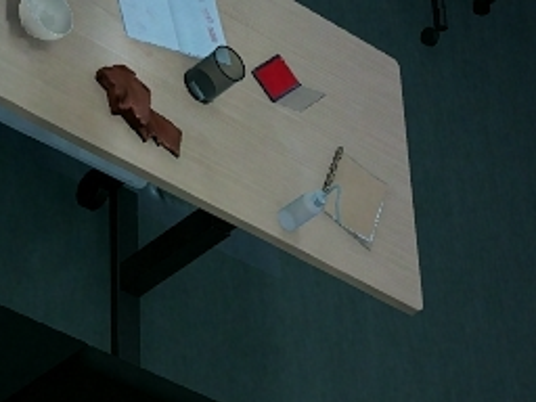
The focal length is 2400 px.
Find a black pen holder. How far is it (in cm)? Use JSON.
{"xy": [206, 80], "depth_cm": 499.0}
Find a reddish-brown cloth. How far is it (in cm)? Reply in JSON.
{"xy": [137, 101], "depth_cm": 483.0}
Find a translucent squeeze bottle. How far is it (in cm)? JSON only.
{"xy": [302, 208], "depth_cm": 496.9}
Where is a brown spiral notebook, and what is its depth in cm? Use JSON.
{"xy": [363, 185], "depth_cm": 525.7}
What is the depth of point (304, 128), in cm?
523.2
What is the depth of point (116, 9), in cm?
499.6
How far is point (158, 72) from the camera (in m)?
4.99
